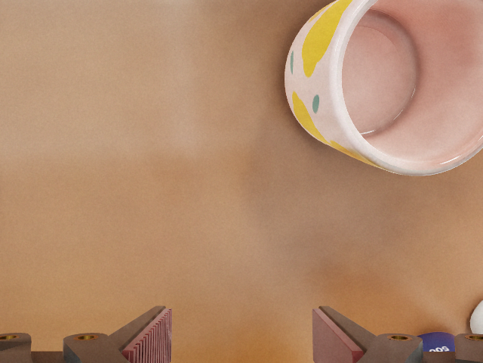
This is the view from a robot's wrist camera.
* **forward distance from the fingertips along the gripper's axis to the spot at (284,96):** 9.9 centimeters.
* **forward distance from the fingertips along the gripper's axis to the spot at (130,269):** 12.8 centimeters.
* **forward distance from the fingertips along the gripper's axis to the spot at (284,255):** 13.8 centimeters.
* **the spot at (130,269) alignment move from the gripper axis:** 8.0 centimeters left and 1.6 centimeters up.
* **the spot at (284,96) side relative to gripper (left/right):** Right.
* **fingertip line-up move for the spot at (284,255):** 3.1 centimeters right and 2.6 centimeters up.
